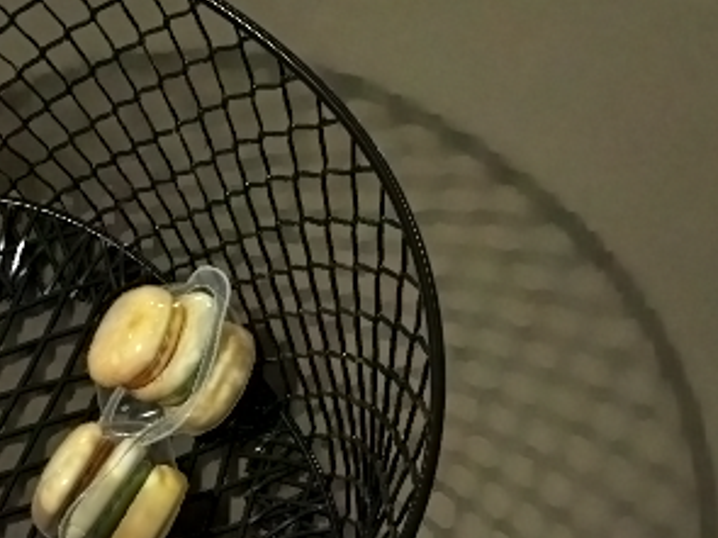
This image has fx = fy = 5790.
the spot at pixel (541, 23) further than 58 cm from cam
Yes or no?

Yes.

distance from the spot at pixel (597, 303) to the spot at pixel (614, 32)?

6 cm.

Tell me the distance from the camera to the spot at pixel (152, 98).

124 cm.

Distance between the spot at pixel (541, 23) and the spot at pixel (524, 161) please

3 cm.

